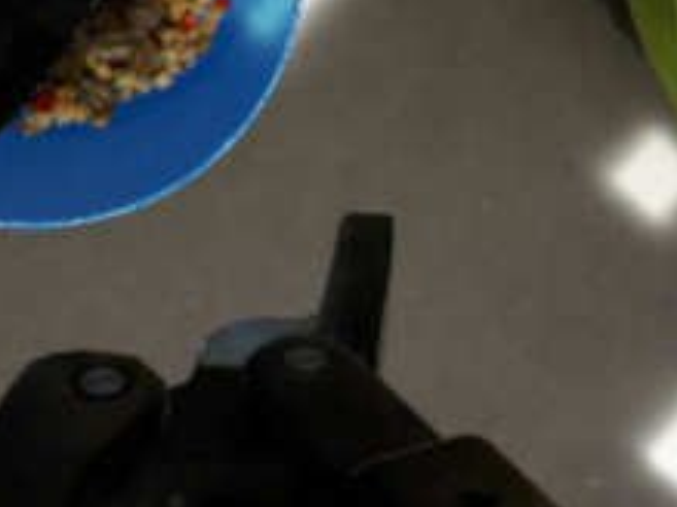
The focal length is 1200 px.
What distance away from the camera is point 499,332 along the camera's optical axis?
1.241 ft

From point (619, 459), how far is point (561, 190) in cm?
10.7

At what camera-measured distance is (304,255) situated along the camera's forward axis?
0.352 m

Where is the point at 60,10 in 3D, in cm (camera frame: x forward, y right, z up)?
(27.8, -6.4, 5.6)

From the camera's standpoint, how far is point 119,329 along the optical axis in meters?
0.351

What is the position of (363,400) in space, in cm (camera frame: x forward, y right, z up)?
(10.9, 0.2, -1.3)

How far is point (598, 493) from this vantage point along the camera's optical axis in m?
0.416

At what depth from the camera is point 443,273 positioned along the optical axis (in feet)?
1.197

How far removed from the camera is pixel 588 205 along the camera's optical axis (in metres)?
0.364

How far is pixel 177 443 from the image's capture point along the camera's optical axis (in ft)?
0.366

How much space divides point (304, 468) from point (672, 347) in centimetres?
31.2

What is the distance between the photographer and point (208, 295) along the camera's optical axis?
13.86 inches

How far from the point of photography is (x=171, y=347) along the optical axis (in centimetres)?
35.7

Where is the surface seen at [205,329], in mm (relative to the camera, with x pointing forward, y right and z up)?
(357, -39, -22)
